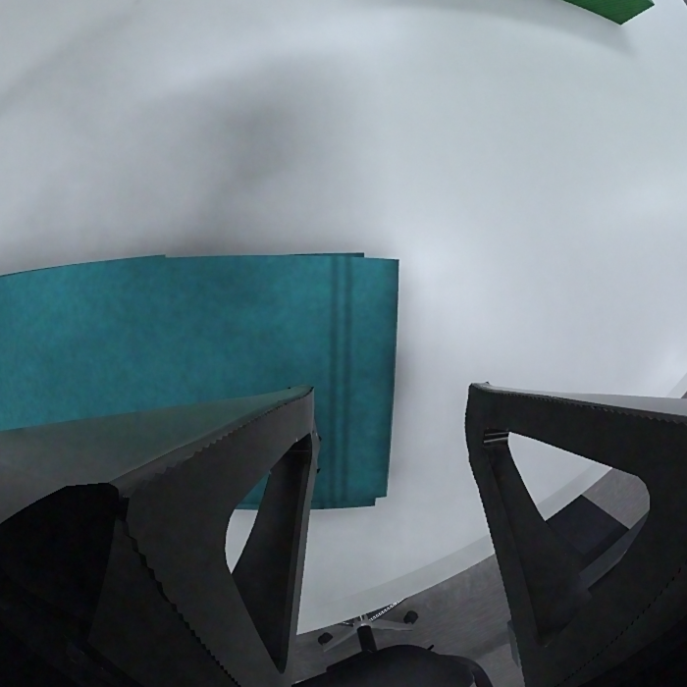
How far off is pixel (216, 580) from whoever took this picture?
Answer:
21 mm
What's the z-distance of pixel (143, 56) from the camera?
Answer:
83 mm
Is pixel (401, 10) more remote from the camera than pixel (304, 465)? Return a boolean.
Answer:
True
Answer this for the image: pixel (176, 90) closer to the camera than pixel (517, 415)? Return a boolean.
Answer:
False
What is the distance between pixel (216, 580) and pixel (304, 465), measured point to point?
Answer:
48 mm
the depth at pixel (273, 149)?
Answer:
99 mm
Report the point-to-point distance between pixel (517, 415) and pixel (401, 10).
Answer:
161 mm
